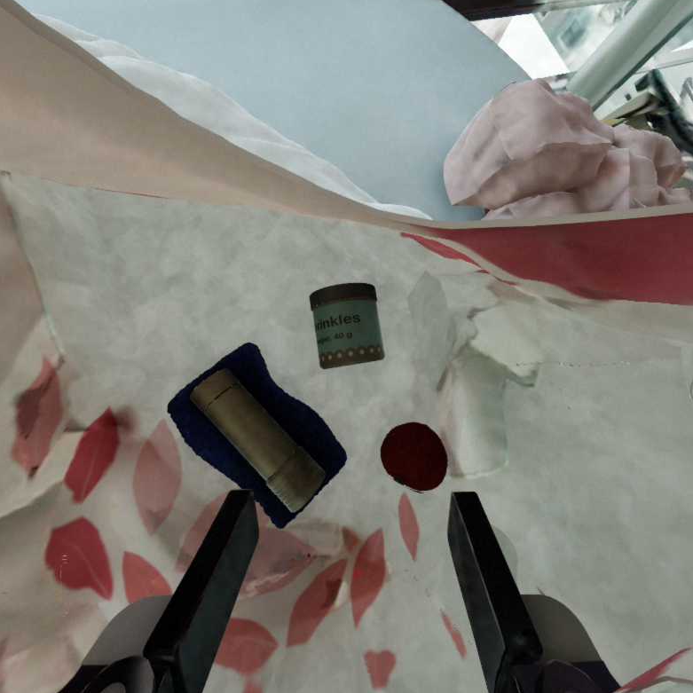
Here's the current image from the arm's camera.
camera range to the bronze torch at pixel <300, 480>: 175 mm
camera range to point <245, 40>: 247 mm
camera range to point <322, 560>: 215 mm
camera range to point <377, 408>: 228 mm
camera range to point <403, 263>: 158 mm
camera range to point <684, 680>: 38 mm
